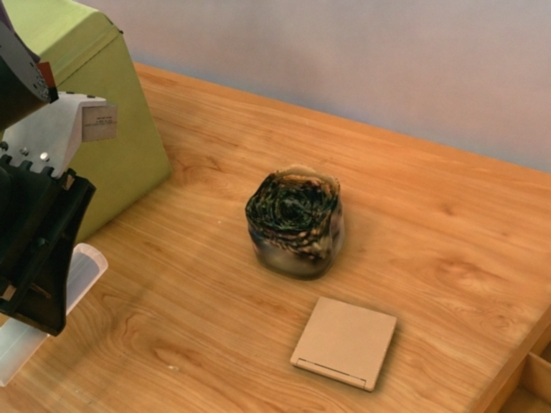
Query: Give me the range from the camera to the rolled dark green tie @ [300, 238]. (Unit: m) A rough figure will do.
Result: 0.46 metres.
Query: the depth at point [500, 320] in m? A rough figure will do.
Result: 0.45 metres.
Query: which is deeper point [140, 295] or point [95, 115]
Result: Point [140, 295].
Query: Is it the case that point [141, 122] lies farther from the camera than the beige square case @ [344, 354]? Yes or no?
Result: Yes.
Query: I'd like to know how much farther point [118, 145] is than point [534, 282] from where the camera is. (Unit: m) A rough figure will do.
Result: 0.10 metres.
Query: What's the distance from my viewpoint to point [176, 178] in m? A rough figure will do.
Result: 0.63 metres.
